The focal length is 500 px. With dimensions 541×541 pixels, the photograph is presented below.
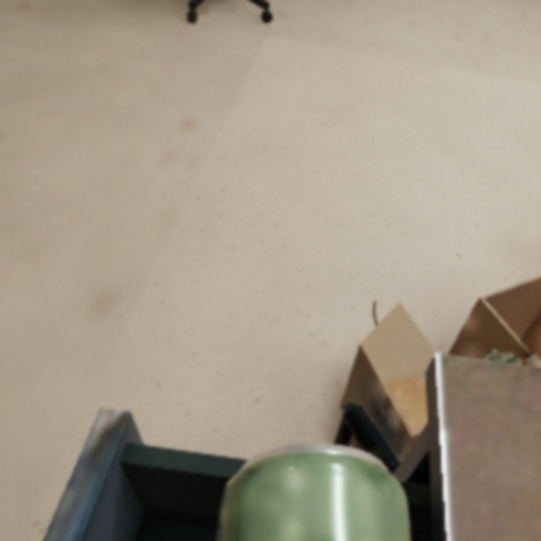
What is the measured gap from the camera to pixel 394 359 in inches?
36.49

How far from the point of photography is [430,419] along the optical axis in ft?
0.826

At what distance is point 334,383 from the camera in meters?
1.172

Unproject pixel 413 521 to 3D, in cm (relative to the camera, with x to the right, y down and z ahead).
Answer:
(9.9, 17.0, 31.8)

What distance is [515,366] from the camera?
10.23 inches

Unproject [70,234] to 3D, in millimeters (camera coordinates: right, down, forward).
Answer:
(-542, -89, 1488)

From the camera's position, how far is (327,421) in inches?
43.48

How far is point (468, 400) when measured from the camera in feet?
0.803

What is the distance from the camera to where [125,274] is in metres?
1.392

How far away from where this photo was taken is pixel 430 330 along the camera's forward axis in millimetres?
1291

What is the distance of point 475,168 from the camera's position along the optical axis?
71.88 inches

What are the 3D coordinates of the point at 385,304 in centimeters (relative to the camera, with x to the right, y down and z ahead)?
(33.0, 10.2, 134.9)
